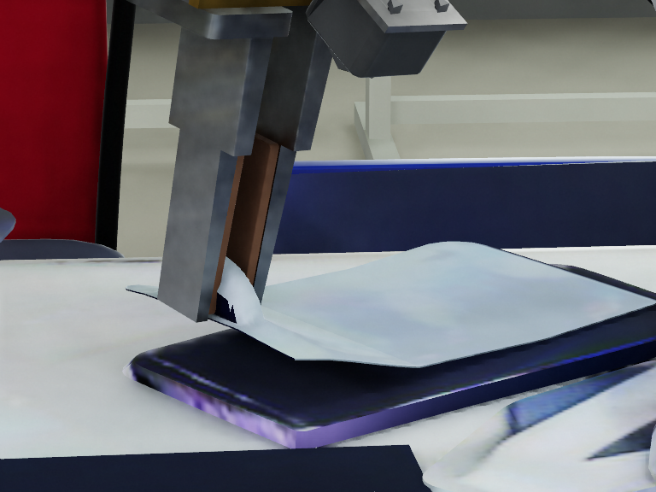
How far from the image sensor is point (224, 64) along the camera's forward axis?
54.7 cm

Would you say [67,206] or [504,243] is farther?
[67,206]

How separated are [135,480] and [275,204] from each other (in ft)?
0.279

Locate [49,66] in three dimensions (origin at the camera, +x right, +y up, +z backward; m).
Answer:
(-0.215, 0.139, -1.717)

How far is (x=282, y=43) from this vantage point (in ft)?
1.847

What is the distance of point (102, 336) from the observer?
2.102 feet

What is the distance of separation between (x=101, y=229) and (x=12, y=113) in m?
0.114

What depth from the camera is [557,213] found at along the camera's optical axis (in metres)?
1.371

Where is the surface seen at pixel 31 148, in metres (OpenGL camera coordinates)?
(-0.232, 0.077, -1.735)

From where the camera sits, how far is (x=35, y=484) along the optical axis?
1.741 feet

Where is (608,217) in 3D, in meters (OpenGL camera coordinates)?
(0.174, 0.018, -1.378)

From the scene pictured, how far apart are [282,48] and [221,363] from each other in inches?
3.63

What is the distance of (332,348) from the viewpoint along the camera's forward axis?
0.573 metres

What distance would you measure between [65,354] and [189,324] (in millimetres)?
43

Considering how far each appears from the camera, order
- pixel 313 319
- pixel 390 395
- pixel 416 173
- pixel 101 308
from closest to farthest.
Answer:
pixel 390 395, pixel 313 319, pixel 101 308, pixel 416 173

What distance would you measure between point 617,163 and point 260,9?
2.815 feet

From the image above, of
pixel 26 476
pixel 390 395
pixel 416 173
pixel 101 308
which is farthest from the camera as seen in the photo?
pixel 416 173

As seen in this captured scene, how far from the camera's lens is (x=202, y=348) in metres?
0.613

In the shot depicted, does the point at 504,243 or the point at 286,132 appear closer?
the point at 286,132

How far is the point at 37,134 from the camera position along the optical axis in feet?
5.683

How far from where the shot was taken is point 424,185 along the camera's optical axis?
1352 millimetres

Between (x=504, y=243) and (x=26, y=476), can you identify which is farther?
(x=504, y=243)

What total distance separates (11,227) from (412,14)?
261 mm
